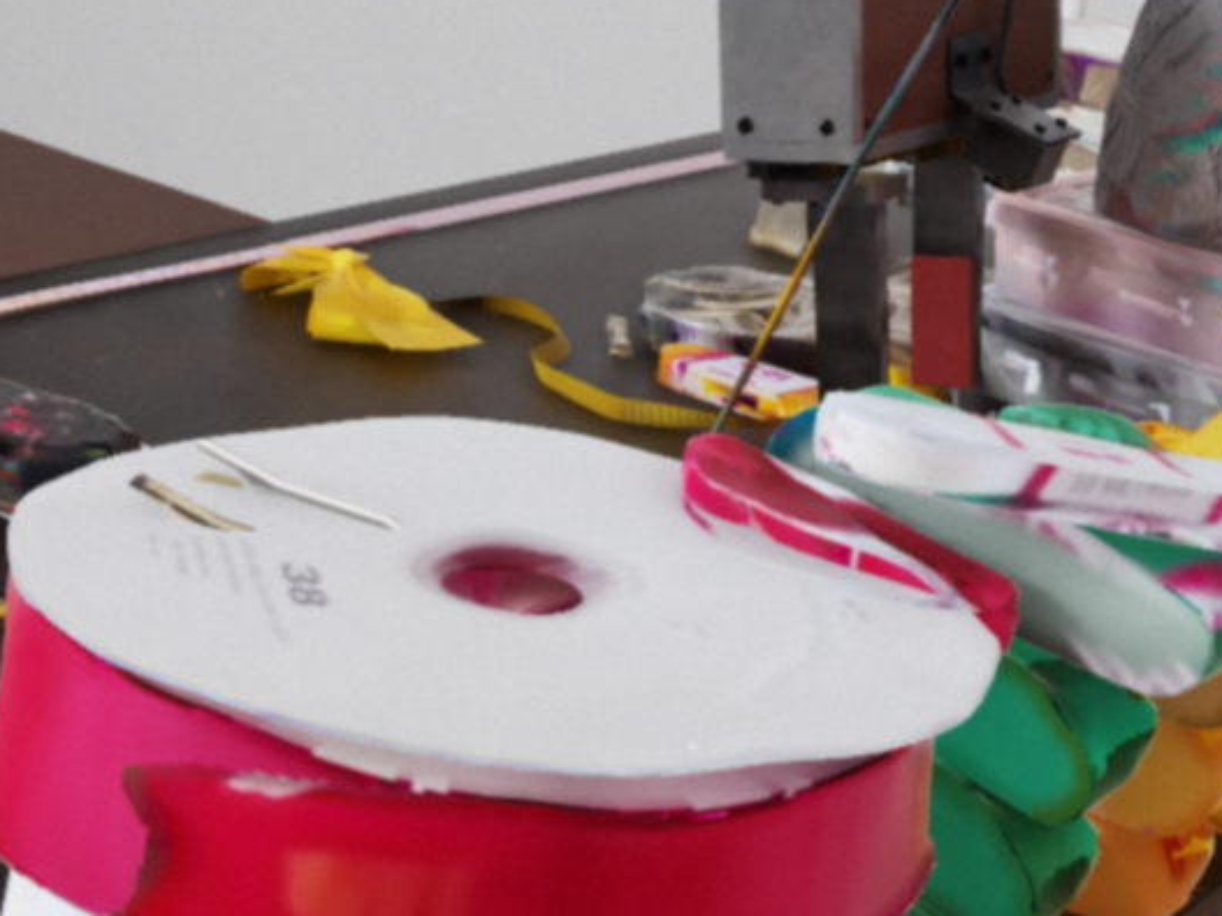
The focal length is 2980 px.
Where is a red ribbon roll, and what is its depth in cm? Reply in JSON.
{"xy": [351, 699], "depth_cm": 50.0}
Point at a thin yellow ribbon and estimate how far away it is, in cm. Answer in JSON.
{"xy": [546, 358], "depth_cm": 100.6}
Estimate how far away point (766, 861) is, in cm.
51.1
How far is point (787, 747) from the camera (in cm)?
49.9
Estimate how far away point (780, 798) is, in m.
0.507
